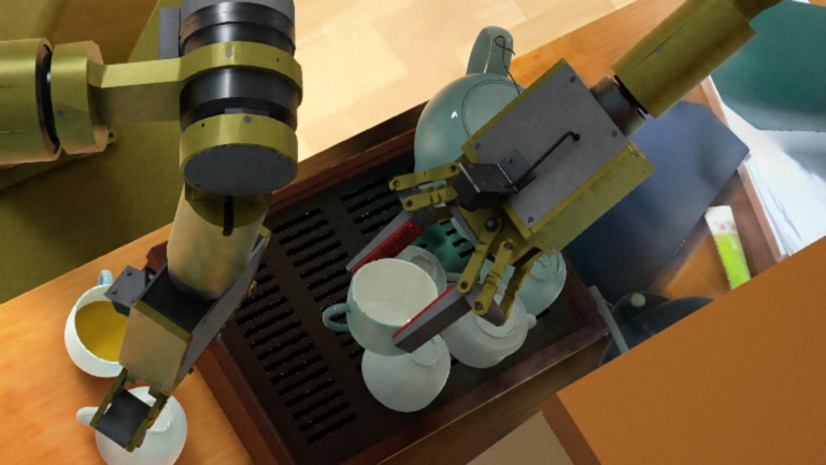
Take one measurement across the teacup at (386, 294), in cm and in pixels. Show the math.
True span ≈ 6.8 cm
Edge pixels: (359, 343), (406, 260)
Apparent span = √((406 − 359)² + (343 − 260)²) = 95 px
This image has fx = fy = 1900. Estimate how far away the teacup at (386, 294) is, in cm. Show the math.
Depth = focal length × true span / apparent span = 1900 × 6.8 / 95 = 136.0 cm
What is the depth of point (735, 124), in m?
1.73
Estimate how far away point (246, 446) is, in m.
1.42
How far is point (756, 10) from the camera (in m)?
1.24
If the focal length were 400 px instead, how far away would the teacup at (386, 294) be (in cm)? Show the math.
Depth = focal length × true span / apparent span = 400 × 6.8 / 95 = 28.6 cm
